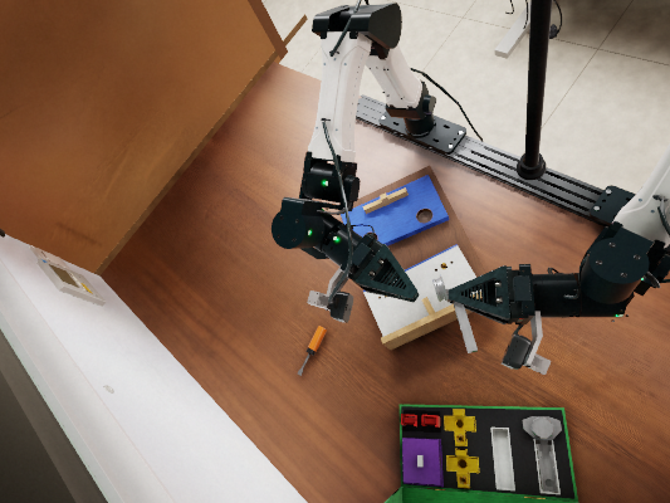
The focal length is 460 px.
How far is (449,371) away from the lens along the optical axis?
873 millimetres

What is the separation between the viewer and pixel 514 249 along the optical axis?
3.021 ft

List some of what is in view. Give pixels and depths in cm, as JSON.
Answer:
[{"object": "yellow cross-shaped block", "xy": [449, 425], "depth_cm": 82.3}, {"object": "purple square block", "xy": [414, 454], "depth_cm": 81.2}, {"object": "mat", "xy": [446, 239], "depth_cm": 97.0}, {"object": "hinge", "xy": [546, 426], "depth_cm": 76.0}, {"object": "case", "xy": [499, 444], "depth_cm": 79.9}]

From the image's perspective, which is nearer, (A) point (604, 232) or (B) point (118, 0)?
(A) point (604, 232)

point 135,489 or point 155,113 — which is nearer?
point 135,489

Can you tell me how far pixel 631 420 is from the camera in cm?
75.7

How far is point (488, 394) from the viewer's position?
83.8 cm

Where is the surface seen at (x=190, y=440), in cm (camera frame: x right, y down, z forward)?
(-23.8, 31.1, 75.2)

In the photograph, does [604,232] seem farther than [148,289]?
No

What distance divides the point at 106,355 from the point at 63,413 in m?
0.18

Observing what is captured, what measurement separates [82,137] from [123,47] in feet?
0.74

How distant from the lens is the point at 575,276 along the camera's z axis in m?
0.62

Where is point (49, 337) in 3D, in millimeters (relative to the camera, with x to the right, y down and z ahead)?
(-468, 141, 737)

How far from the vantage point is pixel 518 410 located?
0.80m

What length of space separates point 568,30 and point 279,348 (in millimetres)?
1815

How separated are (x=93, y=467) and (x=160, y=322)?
22.26 inches

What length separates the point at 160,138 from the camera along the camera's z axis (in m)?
1.20

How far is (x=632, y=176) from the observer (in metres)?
1.65
